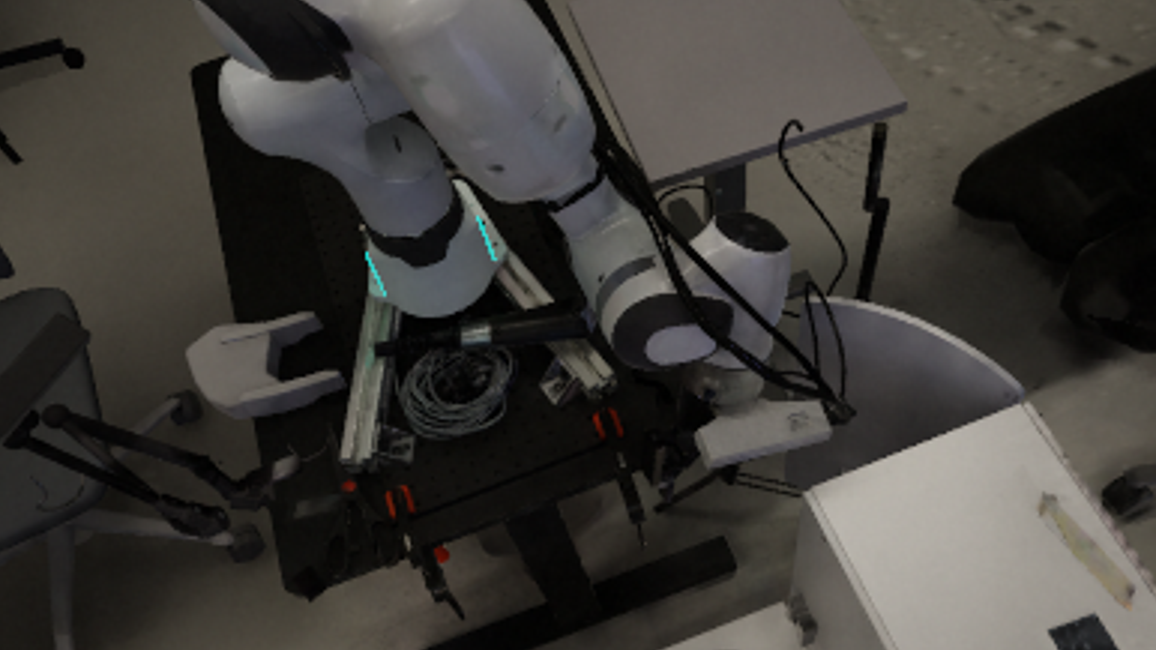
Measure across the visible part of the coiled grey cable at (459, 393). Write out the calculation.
Physical size ≈ 14.5 cm
Endpoints: (395, 393), (508, 393)
Size in pixels = 508 - 395 = 113 px
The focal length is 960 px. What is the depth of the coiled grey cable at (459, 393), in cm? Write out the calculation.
Distance from the camera = focal length * physical size / size in pixels = 960 * 14.5 / 113 = 123.2 cm
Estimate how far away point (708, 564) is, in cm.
177.6
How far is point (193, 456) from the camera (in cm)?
113.7
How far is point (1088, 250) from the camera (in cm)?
188.6
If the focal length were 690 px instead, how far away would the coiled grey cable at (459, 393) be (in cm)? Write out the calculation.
Distance from the camera = focal length * physical size / size in pixels = 690 * 14.5 / 113 = 88.5 cm
